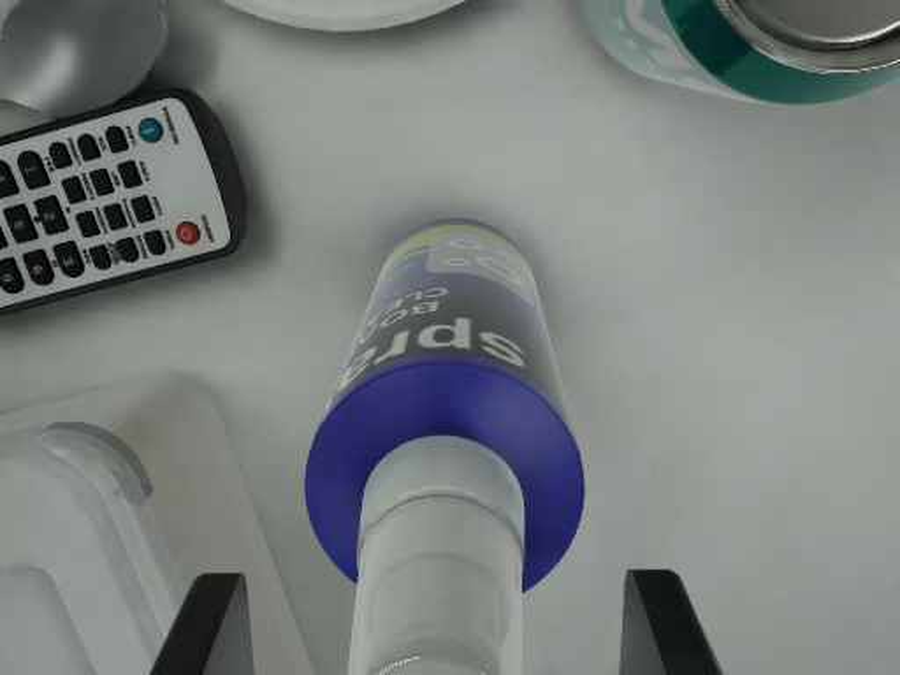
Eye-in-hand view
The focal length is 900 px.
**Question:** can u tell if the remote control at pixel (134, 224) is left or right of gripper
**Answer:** Left

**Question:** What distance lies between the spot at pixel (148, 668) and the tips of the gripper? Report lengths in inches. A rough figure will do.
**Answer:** 4 inches

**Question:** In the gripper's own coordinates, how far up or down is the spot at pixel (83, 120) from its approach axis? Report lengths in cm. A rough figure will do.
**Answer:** 5 centimetres up

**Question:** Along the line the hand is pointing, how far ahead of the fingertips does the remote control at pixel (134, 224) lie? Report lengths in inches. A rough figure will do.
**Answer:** 6 inches

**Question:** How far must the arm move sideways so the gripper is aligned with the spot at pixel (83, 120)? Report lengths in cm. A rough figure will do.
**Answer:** 10 centimetres left

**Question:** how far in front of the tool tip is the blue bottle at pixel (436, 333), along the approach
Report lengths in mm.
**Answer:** 56 millimetres

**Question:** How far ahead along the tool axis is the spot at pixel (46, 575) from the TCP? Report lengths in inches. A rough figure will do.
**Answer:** 2 inches

